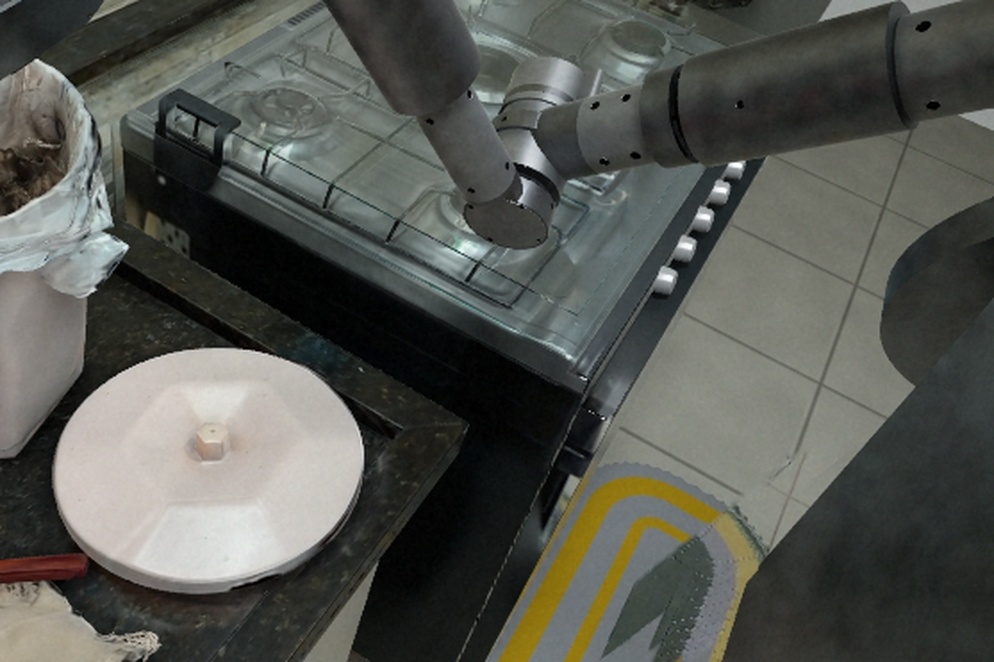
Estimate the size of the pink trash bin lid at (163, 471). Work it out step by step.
True size: about 22.0 cm
Endpoints: (51, 471), (361, 471)
Size in the image = 361 - 51 = 310 px
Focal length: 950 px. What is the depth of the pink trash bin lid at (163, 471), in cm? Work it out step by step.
Depth = focal length * true size / size in the image = 950 * 22.0 / 310 = 67.4 cm
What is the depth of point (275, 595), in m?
0.64
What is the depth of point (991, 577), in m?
0.17
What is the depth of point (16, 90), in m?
0.65
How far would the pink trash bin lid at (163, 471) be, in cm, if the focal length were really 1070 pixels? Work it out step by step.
Depth = focal length * true size / size in the image = 1070 * 22.0 / 310 = 75.9 cm
